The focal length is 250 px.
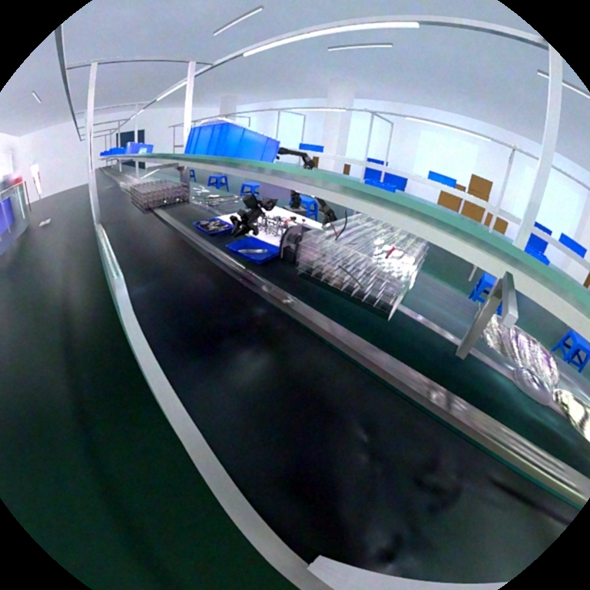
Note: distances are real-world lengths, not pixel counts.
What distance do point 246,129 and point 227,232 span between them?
601 mm

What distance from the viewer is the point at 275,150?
100.8cm

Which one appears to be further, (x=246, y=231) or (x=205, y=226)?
(x=205, y=226)

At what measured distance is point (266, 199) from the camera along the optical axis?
1204 millimetres

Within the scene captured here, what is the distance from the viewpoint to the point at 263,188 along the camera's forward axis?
1164 millimetres

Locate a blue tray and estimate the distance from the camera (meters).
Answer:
[250, 242], 1.224 meters

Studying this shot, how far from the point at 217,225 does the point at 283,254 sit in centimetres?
52.0

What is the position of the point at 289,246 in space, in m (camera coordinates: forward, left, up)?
(1.100, 0.026, 0.217)

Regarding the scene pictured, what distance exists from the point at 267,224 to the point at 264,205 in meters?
0.24

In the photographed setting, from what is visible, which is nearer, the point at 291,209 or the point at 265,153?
the point at 265,153

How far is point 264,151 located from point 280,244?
1.425 feet

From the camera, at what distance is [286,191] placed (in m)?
1.07

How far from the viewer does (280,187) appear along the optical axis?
1.08 meters

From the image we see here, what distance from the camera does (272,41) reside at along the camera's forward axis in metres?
0.91

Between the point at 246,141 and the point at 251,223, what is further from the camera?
the point at 251,223

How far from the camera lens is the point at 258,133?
0.89 m

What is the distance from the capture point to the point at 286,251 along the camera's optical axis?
1086mm

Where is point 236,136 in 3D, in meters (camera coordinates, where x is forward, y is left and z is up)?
(0.840, 0.235, 0.644)
